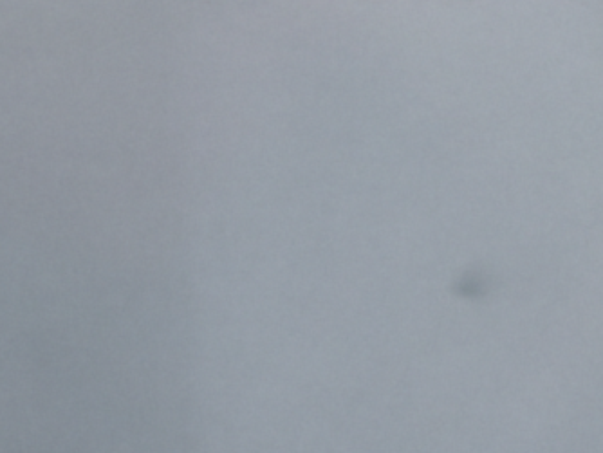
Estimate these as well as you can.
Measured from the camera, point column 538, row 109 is 15.2 centimetres away.
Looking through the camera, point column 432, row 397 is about 13.9 centimetres away.
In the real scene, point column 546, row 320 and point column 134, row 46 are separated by 5.7 centimetres, point to point.
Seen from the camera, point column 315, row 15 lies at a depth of 16.1 centimetres.
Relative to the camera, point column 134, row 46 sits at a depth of 16.1 centimetres.
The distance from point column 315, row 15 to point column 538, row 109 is 2.8 centimetres.
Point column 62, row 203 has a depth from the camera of 15.3 centimetres.
